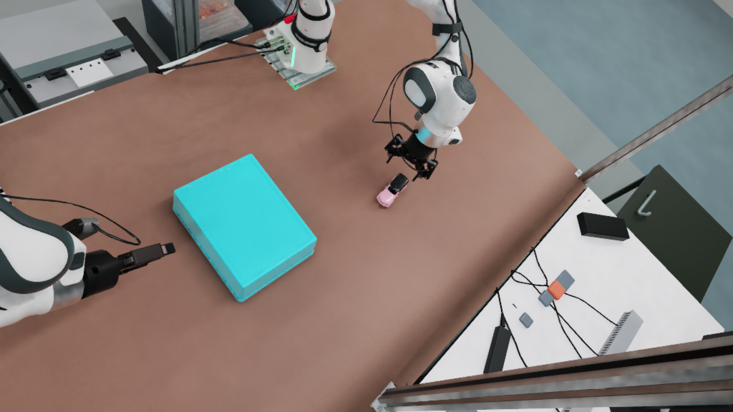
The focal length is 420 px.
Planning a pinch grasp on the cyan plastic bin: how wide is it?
10.0 in
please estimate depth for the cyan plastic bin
42.1 in
